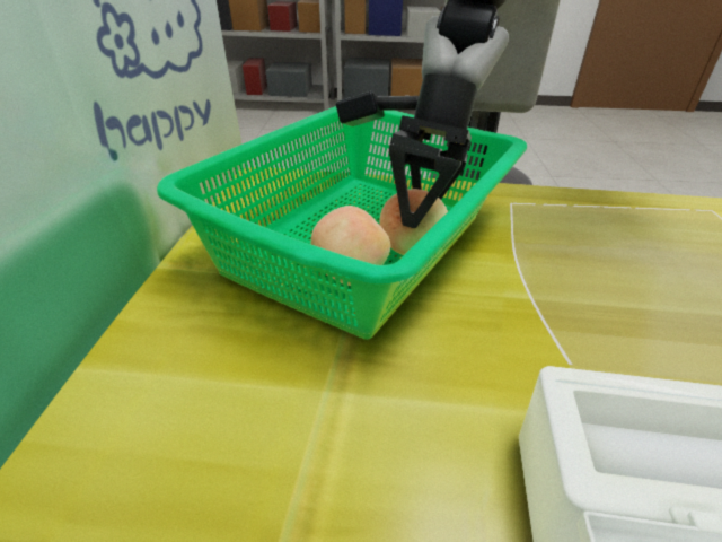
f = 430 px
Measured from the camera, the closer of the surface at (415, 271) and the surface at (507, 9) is the surface at (415, 271).
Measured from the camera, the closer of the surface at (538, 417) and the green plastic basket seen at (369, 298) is the surface at (538, 417).
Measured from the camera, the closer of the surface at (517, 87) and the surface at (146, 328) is the surface at (146, 328).
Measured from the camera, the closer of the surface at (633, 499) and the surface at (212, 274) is the surface at (633, 499).
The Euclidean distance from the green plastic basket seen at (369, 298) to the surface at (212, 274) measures 21.6 centimetres.
